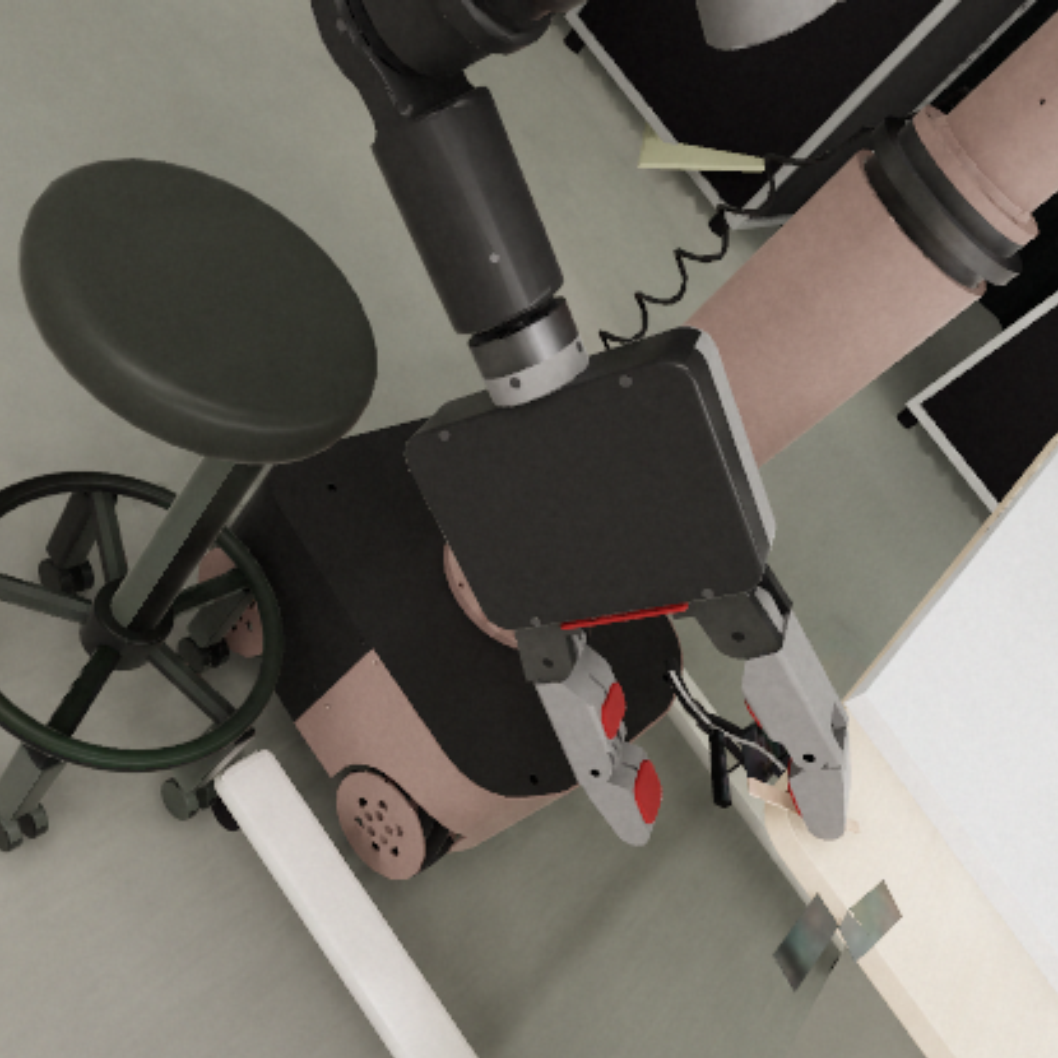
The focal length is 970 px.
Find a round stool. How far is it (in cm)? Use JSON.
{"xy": [240, 335], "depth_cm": 69.4}
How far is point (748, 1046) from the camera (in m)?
1.392
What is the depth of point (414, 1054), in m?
1.000
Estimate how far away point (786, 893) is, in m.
1.606
